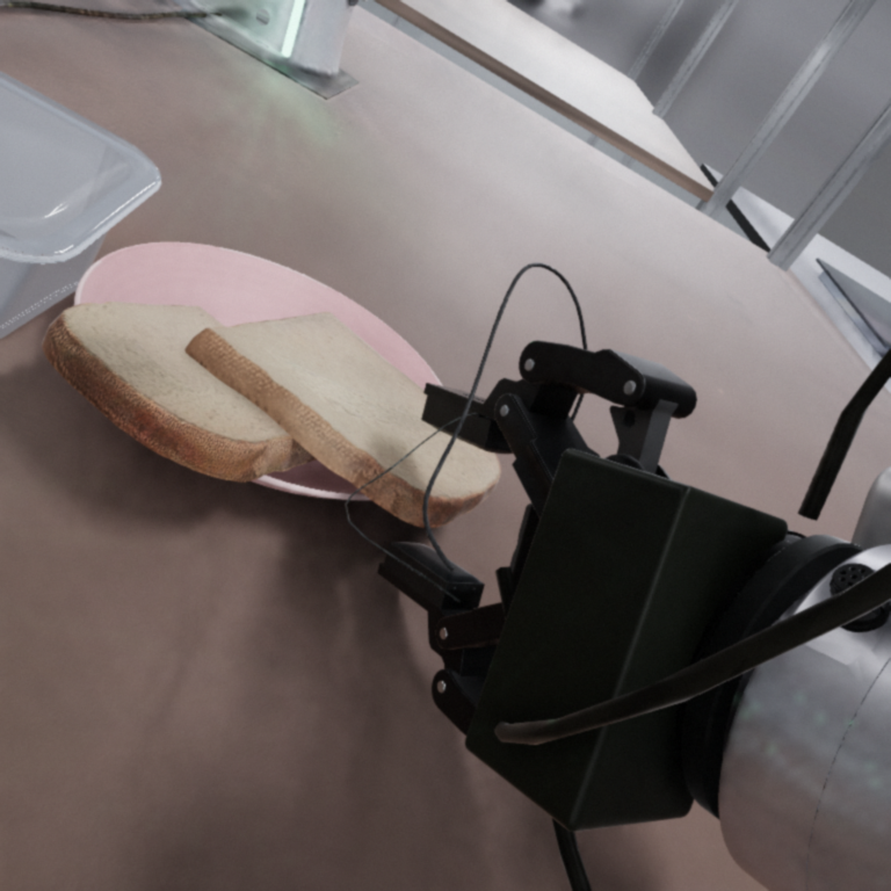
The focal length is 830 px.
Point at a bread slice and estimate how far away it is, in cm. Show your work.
Location: (143, 364)
Edges: (89, 302), (277, 470)
Size in pixels = sqrt((277 - 89)**2 + (470 - 302)**2) = 252 px
Physical size ~ 10.6 cm
Depth = focal length * physical size / size in pixels = 830 * 10.6 / 252 = 34.9 cm
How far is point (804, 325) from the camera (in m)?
1.33
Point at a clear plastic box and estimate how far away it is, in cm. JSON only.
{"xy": [43, 288], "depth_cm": 37.4}
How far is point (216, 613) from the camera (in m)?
0.31
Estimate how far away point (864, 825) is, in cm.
15.2
